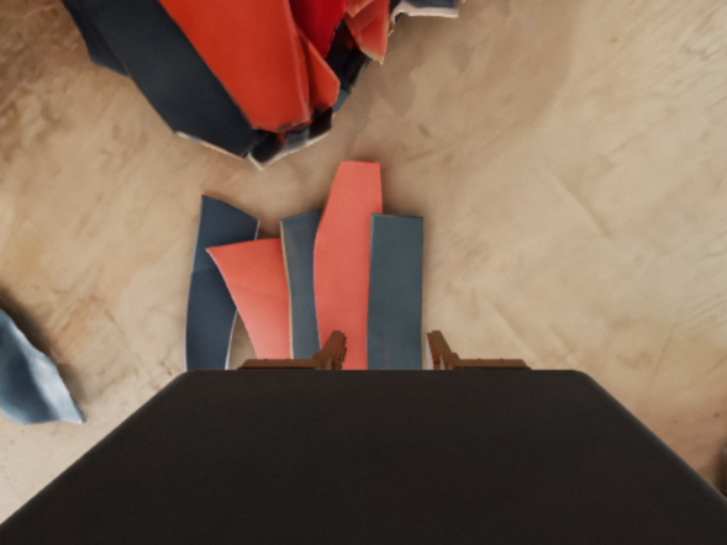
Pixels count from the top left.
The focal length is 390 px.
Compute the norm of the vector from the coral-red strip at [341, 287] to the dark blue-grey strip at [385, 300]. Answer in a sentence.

The estimated distance from the dark blue-grey strip at [385, 300] to the coral-red strip at [341, 287] is 2.4 centimeters.

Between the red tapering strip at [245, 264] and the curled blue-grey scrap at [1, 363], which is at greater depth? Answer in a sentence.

Of the red tapering strip at [245, 264] and the curled blue-grey scrap at [1, 363], the camera is farther from the curled blue-grey scrap.

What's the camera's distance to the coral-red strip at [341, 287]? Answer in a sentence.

The coral-red strip at [341, 287] has a depth from the camera of 20.6 centimeters.

